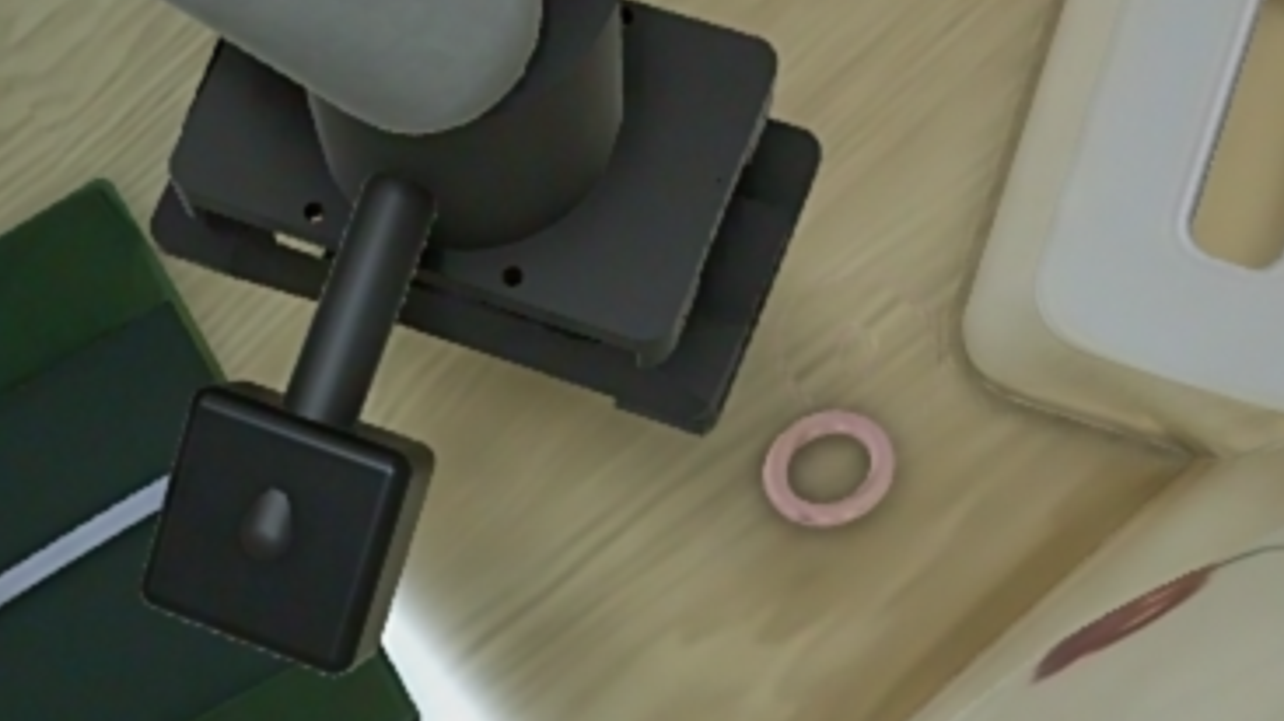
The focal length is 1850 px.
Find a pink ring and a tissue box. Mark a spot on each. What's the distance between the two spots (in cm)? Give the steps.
Pink ring: at (886, 463), depth ≈ 65.3 cm
Tissue box: at (1047, 309), depth ≈ 57.8 cm
Offset across the image ≈ 5.2 cm
Depth offset = 65.3 - 57.8 = 7.5 cm
Distance = √(offset across the image² + depth offset²) = √(5.2² + 7.5²) = 9.1 cm
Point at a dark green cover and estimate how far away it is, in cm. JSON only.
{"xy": [54, 376], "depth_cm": 67.7}
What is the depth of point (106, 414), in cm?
67.6
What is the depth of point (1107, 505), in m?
0.656
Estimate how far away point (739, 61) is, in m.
0.346
